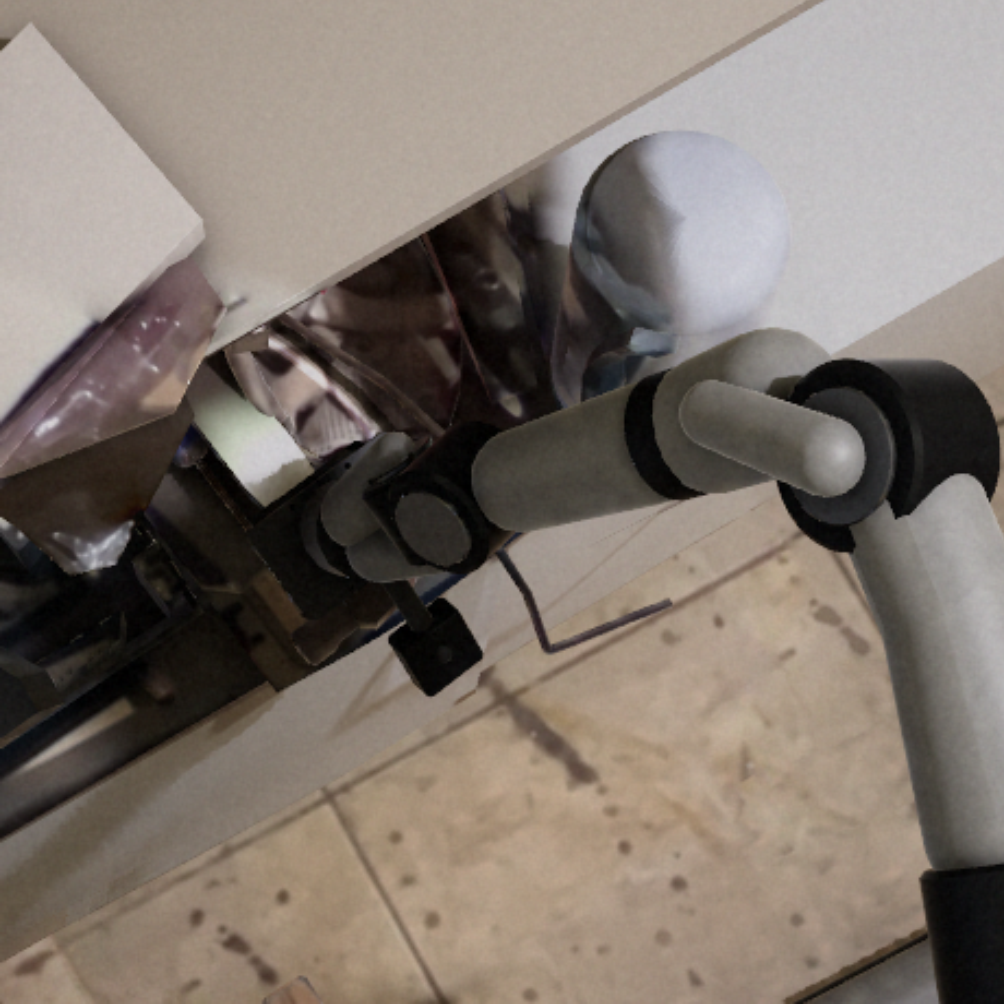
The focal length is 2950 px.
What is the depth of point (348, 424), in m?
1.82
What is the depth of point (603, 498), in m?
1.45
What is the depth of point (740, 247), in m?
1.65
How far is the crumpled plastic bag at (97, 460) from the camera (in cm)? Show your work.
Real size ≈ 13.7 cm
Endpoints: (28, 537), (217, 329)
Apparent size = √((217 − 28)² + (537 − 329)²) = 281 px
Depth = focal length × real size ÷ apparent size = 2950 × 13.7 ÷ 281 = 143.8 cm
